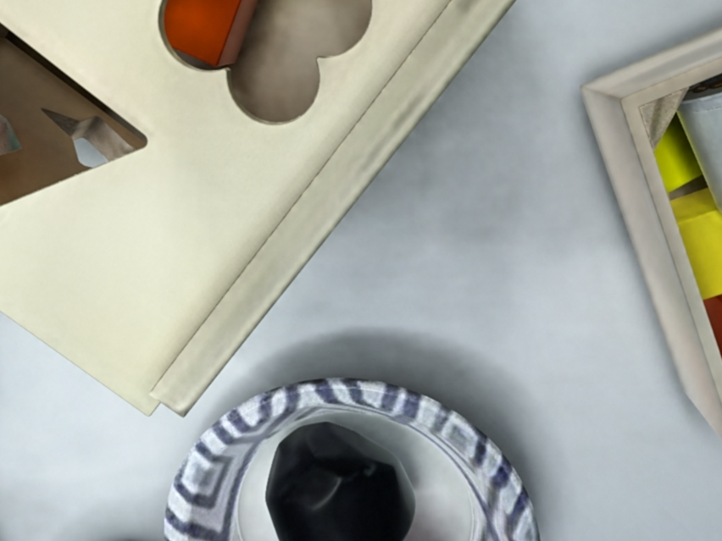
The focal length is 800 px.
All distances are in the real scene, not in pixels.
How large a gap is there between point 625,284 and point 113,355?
206mm

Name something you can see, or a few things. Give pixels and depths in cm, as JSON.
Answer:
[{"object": "black faceted block", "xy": [350, 497], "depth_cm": 29.3}]

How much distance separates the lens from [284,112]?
0.292m

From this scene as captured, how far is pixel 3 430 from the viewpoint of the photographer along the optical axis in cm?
35.5

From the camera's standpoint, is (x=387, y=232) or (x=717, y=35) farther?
(x=387, y=232)

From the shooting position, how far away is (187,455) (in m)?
0.311

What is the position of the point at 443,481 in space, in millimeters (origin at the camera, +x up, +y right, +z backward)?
(-91, 36, -346)

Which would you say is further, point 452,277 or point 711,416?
point 452,277

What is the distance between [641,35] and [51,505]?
1.050 feet

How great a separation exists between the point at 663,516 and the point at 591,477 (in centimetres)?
3.6

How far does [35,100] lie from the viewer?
0.859ft

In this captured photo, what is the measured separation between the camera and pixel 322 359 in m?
0.335

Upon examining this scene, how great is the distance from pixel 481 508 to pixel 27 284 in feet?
0.694

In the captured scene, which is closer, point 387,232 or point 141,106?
point 141,106

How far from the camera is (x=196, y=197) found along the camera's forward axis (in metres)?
0.183

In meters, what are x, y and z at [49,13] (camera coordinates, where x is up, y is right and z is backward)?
(0.056, -0.068, -0.173)

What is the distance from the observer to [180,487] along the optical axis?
0.313 m

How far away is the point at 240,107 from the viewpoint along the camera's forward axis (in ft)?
0.582
